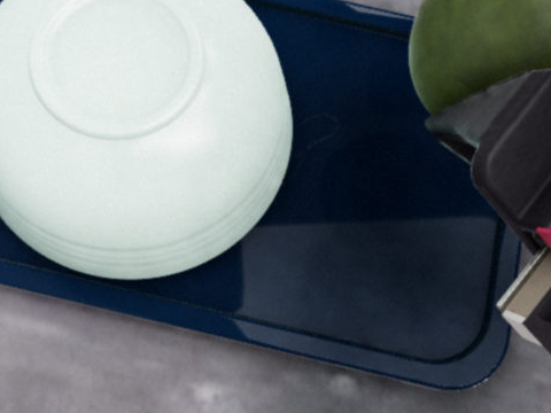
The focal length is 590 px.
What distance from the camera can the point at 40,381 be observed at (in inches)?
9.16

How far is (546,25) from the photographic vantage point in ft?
0.555

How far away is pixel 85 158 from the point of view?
19.7cm

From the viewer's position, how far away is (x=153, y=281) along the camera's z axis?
0.243 m

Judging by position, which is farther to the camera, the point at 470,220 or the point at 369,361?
the point at 470,220

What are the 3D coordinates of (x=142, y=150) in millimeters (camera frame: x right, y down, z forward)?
(-45, -19, 199)

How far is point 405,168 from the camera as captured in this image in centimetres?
27.0

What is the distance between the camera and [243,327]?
239 millimetres

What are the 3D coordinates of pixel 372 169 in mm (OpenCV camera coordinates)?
(42, -16, 268)

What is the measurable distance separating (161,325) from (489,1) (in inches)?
6.56

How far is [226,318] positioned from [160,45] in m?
0.108

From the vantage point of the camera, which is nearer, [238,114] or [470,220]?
[238,114]

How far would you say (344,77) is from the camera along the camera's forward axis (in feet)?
0.916

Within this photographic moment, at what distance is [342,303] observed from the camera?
250 millimetres

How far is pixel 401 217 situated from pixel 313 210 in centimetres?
3.8

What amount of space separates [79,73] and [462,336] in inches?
7.20

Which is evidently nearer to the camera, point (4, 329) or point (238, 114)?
point (238, 114)
